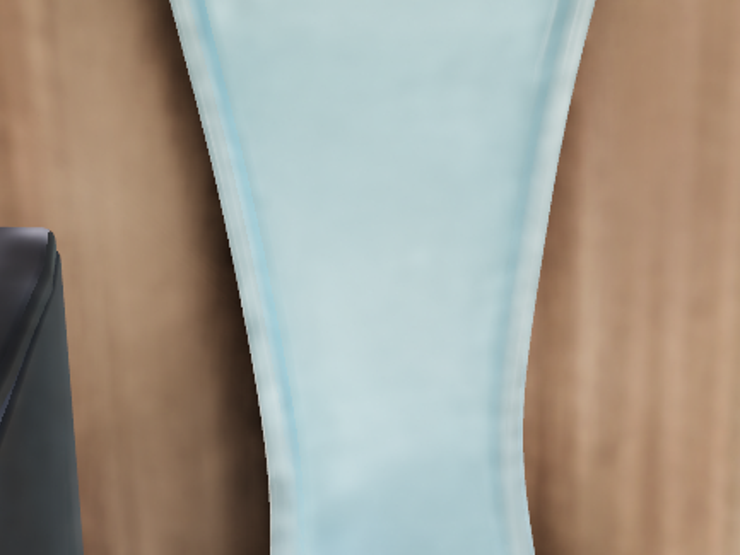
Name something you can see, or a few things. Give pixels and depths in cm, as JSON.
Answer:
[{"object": "light blue brush", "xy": [390, 359], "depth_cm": 10.9}]

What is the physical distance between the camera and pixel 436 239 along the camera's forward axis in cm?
11.0

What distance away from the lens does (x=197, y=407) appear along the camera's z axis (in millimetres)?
121

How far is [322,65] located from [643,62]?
0.020 metres

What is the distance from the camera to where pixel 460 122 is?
0.361 feet

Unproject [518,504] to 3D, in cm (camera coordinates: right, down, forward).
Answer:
(0.9, 1.3, 10.5)

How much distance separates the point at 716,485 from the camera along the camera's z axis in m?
0.122

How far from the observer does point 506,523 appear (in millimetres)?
105

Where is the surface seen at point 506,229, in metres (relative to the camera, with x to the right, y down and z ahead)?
(0.008, -0.003, 0.110)

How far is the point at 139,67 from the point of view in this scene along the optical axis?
0.369 ft

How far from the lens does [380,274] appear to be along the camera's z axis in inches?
4.31

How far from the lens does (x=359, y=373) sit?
108 millimetres
